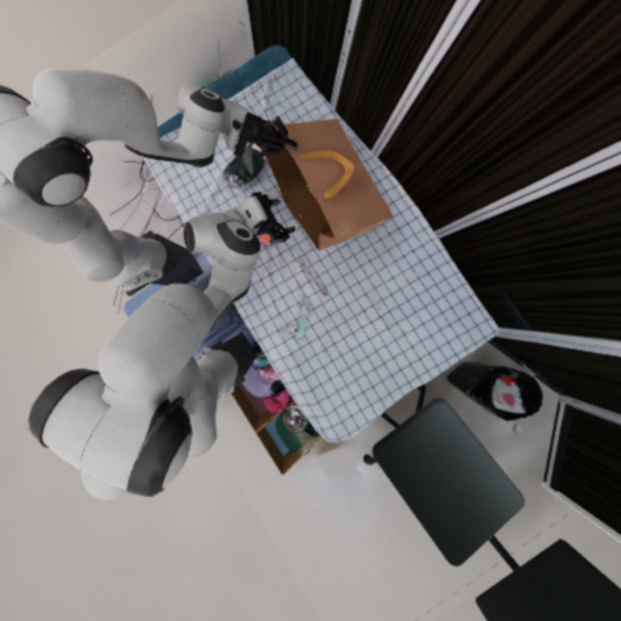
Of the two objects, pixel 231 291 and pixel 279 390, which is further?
pixel 279 390

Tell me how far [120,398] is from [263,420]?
1.309 meters

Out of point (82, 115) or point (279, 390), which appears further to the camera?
point (279, 390)

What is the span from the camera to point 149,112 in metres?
0.469

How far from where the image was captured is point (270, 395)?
1531 mm

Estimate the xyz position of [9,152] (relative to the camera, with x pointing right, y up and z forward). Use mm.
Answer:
(-440, 228, 343)

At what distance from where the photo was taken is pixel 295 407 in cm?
161.0

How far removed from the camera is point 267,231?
75.7 cm

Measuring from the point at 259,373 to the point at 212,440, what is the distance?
0.814 metres

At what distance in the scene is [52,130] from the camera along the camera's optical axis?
366 mm

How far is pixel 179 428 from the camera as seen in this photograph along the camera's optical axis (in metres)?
0.382

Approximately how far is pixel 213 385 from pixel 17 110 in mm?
707

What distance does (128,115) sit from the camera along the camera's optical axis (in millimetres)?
432

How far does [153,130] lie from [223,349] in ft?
2.411

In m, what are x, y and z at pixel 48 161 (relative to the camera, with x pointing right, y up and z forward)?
(-0.389, 0.219, 0.358)

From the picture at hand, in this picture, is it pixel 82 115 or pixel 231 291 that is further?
pixel 231 291

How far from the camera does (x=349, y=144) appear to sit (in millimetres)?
957
